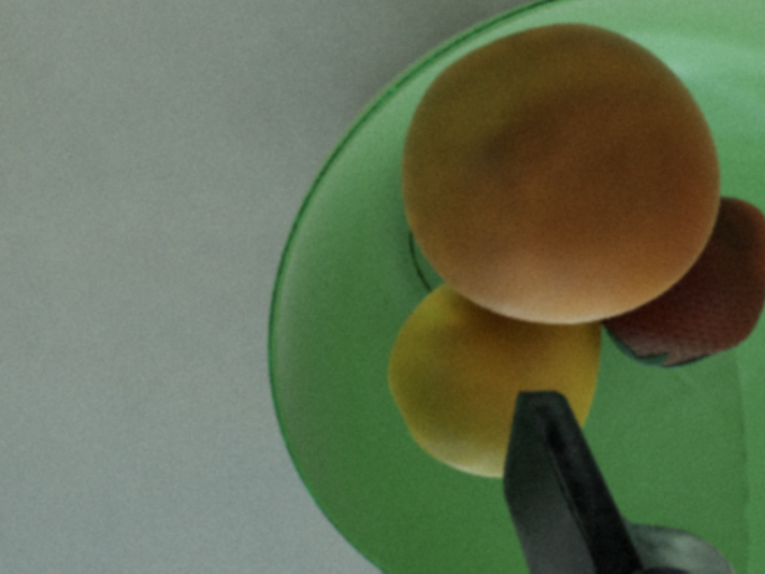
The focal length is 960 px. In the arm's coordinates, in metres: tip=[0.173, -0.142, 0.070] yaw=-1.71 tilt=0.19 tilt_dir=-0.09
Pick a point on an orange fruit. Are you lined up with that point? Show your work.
Orange fruit: at (553, 227)
Going straight down, the gripper lands at: (247, 191)
Gap right in the image ~ 0.063 m
Gap up in the image ~ 0.016 m (measured in the arm's xy plane; from this camera angle, the point appears below the landing spot)
Image right, in the arm's axes = (cos(yaw), sin(yaw)) = (cos(-1.71), sin(-1.71)) = (-0.139, -0.990)
Image up, in the arm's axes = (-sin(yaw), cos(yaw)) = (0.990, -0.139)
Move = gap right * image right + gap up * image up = 0.063 * (-0.139, -0.990) + 0.016 * (0.990, -0.139) = (0.007, -0.065) m
Goal = tip + move = (0.173, -0.142) + (0.007, -0.065) = (0.180, -0.207) m
Length of the move = sqrt(0.007**2 + (-0.065)**2) = 0.065 m
Lined up (within 0.02 m)? 0.065 >= 0.02, so no
